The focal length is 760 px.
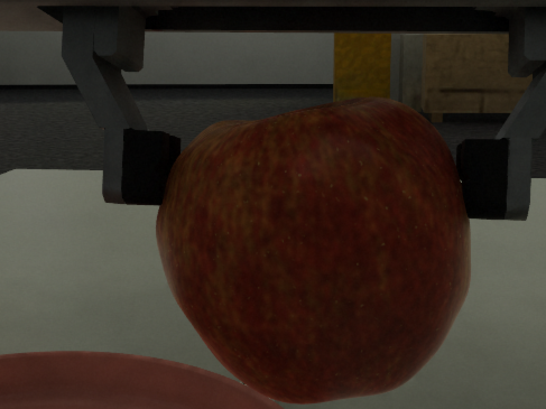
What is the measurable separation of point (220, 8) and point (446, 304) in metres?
0.095

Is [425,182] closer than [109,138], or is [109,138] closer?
[425,182]

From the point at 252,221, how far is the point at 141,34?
0.072 metres

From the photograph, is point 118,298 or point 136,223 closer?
point 118,298

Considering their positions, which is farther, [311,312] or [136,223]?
[136,223]

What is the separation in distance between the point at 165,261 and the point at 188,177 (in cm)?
2.3

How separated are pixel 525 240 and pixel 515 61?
36.4 cm

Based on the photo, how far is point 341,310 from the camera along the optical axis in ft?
0.505

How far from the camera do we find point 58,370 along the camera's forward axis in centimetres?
29.4

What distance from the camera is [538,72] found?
0.180 meters

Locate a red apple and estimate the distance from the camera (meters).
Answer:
[369,265], 0.152 meters

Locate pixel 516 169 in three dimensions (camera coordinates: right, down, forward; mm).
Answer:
(53, -8, 169)

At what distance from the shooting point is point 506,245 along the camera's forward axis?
0.506m

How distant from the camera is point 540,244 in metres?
0.508

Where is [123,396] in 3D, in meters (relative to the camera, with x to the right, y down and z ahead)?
(-0.057, 0.073, 0.289)

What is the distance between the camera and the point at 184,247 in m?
0.165

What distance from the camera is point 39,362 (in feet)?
0.963

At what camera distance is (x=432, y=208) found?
0.158m
